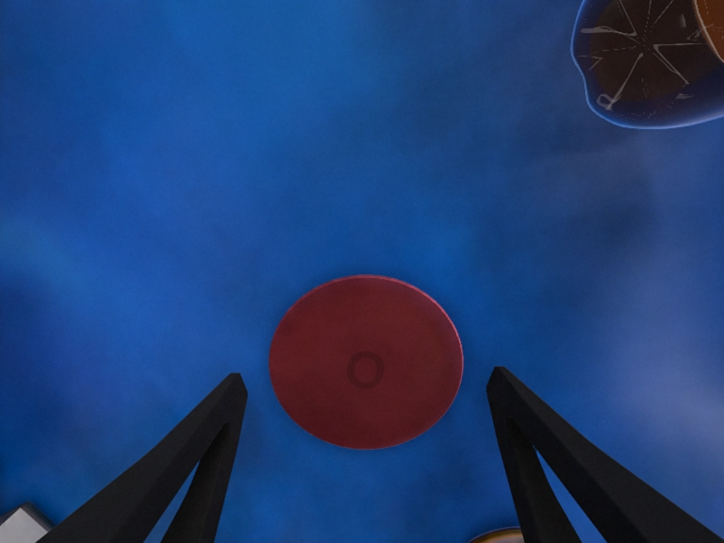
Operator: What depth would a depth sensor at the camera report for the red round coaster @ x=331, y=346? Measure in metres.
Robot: 0.129
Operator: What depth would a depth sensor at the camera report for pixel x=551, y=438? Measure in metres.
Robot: 0.071
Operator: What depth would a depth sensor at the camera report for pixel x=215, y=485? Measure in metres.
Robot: 0.086
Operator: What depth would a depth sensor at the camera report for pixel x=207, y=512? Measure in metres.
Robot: 0.082
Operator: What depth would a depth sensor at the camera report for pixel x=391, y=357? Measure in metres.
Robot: 0.131
